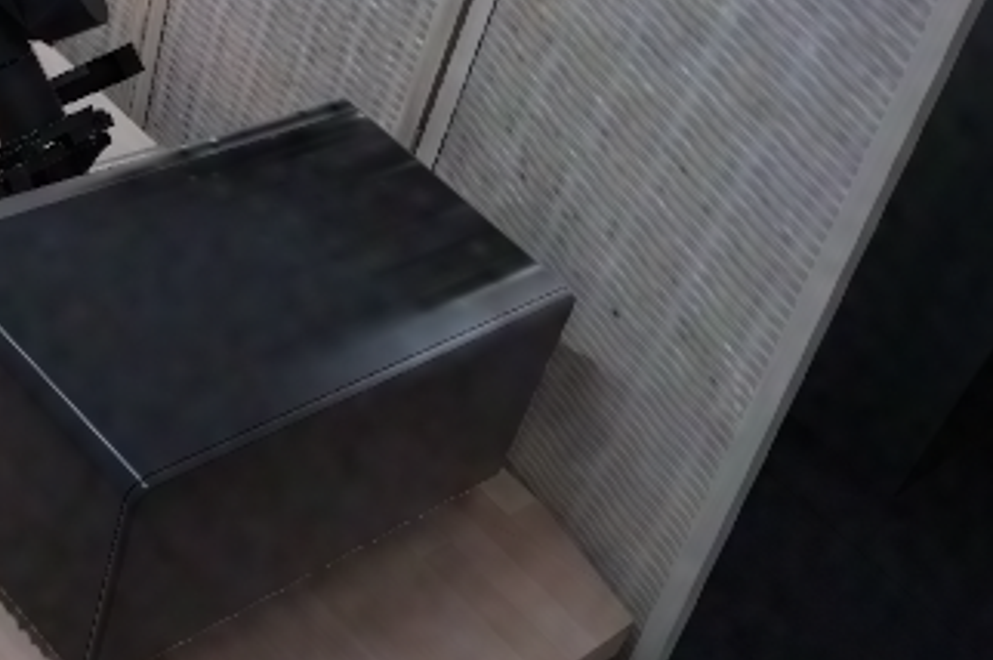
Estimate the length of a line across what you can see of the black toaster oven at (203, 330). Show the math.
Physical size ≈ 33.7 cm
Edges: (111, 157), (328, 564)
Size in the image = √((328 - 111)² + (564 - 157)²) = 461 px
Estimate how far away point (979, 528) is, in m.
2.828
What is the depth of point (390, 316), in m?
1.179
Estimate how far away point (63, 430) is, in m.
1.031
